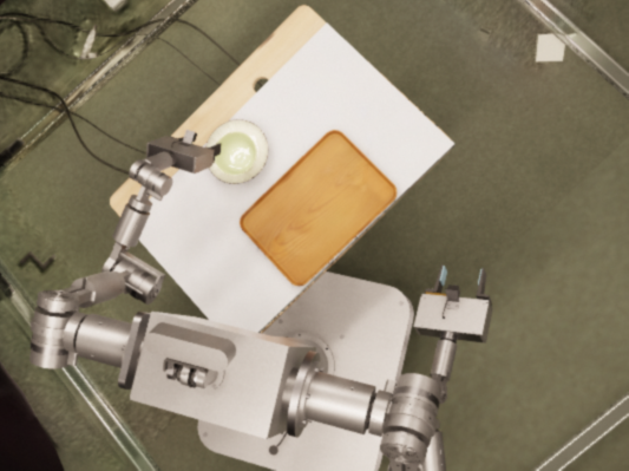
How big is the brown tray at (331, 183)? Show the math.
Physical span ≈ 38.2 cm
Opposite edges: (266, 257), (368, 158)
Span in the image = √((368 - 266)² + (257 - 158)²) = 142 px
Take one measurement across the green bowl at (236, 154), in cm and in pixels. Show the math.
Physical span ≈ 12.2 cm
Opposite edges: (236, 131), (236, 175)
Span in the image = 175 - 131 = 44 px
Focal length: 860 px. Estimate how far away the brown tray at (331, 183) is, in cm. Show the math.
Depth = focal length · physical span / span in the image = 860 · 38.2 / 142 = 231.4 cm
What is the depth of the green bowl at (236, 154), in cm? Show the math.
Depth = focal length · physical span / span in the image = 860 · 12.2 / 44 = 238.5 cm
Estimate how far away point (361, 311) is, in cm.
248.5
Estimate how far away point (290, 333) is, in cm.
252.8
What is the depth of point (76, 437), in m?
3.098
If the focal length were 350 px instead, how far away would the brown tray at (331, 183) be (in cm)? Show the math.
Depth = focal length · physical span / span in the image = 350 · 38.2 / 142 = 94.2 cm
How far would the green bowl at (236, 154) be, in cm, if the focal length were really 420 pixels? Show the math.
Depth = focal length · physical span / span in the image = 420 · 12.2 / 44 = 116.5 cm
